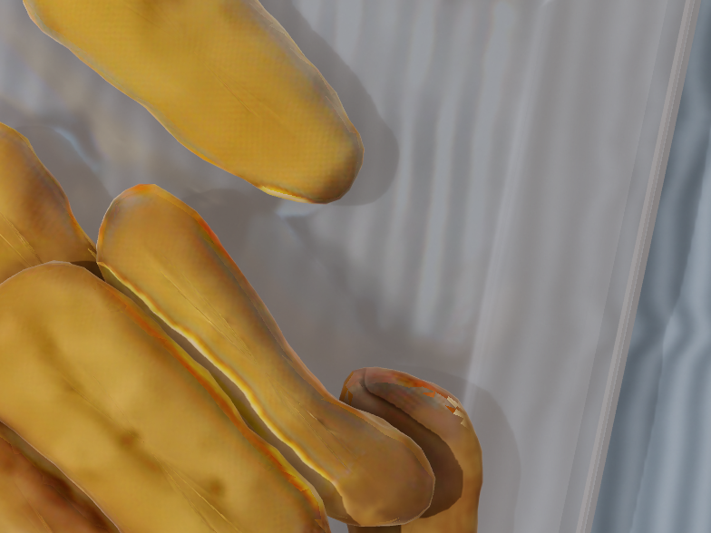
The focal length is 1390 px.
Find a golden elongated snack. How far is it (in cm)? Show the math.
Pixel: (90, 390)
Opposite edges: (92, 501), (216, 381)
Size in pixels = √((216 - 92)² + (501 - 381)²) = 173 px
Real size ≈ 4.7 cm
Depth = focal length × real size / size in pixels = 1390 × 4.7 / 173 = 37.8 cm
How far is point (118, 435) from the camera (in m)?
0.372
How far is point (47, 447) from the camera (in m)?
0.376
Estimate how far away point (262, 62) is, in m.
0.397
